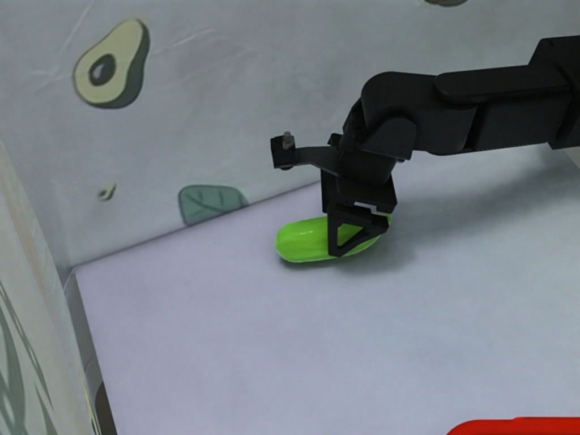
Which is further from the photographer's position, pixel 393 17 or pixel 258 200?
pixel 258 200

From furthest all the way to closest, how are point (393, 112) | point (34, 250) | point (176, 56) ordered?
point (176, 56)
point (393, 112)
point (34, 250)

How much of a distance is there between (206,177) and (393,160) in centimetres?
24.8

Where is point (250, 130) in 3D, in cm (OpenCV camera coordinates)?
(-4.5, -10.0, 124.5)

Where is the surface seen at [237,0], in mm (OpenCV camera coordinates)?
(-55, -228, 1140)

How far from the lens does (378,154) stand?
1.112 meters

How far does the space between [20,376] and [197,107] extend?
0.989 m

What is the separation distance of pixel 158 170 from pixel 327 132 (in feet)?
0.677

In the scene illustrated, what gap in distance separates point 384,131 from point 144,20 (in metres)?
0.276

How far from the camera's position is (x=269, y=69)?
1204 millimetres

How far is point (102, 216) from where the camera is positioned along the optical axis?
1254mm

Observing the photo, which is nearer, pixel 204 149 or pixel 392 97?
pixel 392 97

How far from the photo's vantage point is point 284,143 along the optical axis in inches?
44.21

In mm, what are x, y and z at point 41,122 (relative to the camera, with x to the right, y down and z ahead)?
(-266, -102, 1160)

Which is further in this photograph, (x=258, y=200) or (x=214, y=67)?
(x=258, y=200)

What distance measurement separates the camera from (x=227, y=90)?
1203mm

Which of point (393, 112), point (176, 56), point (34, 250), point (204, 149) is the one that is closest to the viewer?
point (34, 250)

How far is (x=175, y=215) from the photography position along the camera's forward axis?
128.4 centimetres

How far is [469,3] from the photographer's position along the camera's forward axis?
123.3 cm

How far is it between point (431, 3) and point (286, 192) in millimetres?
286

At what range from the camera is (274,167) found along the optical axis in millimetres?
1135

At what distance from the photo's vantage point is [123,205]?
49.24 inches

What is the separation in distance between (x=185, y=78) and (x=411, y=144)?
26.2cm
